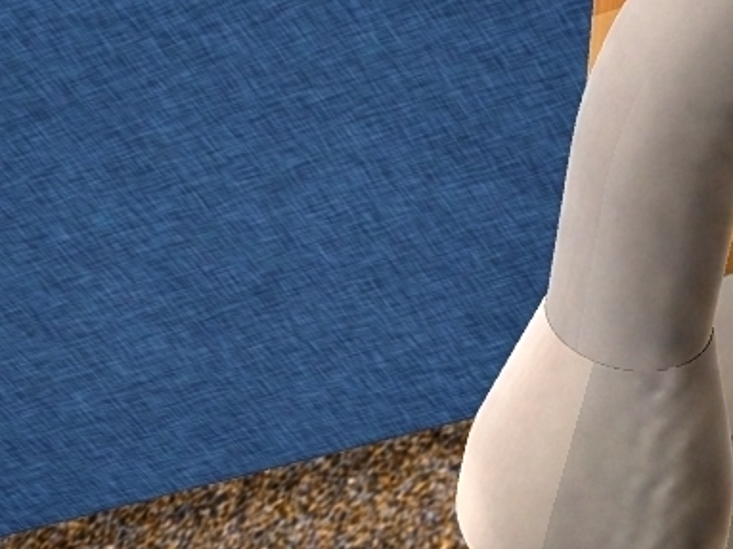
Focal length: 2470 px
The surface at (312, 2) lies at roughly 1.15 m from the camera.
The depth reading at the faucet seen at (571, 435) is 0.35 m.
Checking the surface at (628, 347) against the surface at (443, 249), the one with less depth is the surface at (628, 347).
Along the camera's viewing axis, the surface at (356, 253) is 1.27 m out.
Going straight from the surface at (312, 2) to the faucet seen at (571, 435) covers 0.82 m.
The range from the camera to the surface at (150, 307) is 1.32 m.
